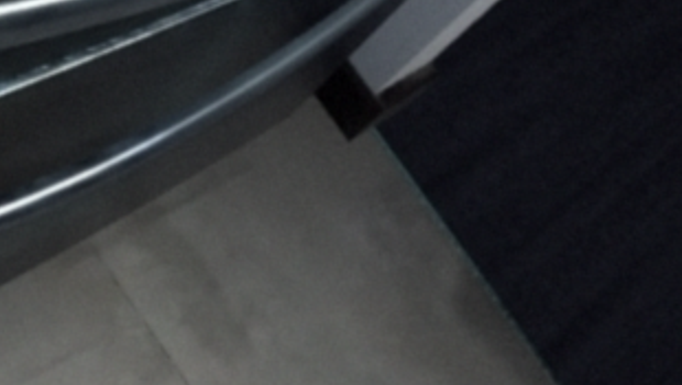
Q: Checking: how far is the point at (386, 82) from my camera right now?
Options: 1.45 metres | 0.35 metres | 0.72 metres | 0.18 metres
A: 1.45 metres
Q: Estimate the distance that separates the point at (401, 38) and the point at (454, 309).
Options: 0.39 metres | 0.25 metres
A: 0.39 metres
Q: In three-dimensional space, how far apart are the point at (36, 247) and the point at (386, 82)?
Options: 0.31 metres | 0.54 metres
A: 0.54 metres
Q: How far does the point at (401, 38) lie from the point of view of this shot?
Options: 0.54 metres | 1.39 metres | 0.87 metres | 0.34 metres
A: 1.39 metres
